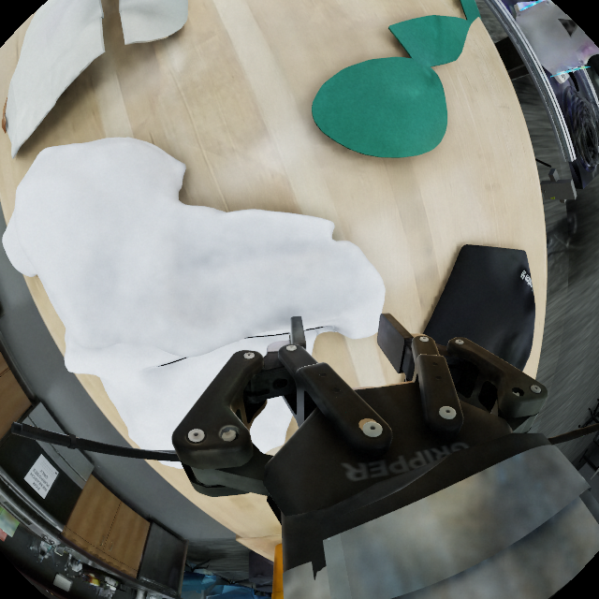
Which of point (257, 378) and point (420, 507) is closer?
point (420, 507)

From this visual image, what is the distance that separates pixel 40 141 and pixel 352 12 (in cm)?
32.7

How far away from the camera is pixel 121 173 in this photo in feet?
0.419

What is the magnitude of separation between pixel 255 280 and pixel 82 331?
0.392 ft

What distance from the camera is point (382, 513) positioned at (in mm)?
31

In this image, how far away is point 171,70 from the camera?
150mm

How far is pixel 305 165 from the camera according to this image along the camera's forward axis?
0.192 metres

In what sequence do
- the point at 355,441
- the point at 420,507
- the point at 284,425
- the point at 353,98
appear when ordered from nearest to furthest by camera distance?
the point at 420,507 → the point at 355,441 → the point at 353,98 → the point at 284,425

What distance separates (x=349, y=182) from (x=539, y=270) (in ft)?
0.898

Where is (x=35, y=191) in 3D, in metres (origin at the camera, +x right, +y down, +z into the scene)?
(-0.156, -0.064, 0.094)

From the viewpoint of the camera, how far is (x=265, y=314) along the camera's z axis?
16.1 cm

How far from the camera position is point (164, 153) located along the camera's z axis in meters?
0.162

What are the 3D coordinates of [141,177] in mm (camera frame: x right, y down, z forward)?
(-101, -78, 140)

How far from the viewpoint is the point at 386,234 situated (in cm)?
21.6

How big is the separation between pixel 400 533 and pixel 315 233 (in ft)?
0.596

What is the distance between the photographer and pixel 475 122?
0.602 feet

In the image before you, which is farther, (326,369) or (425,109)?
(425,109)
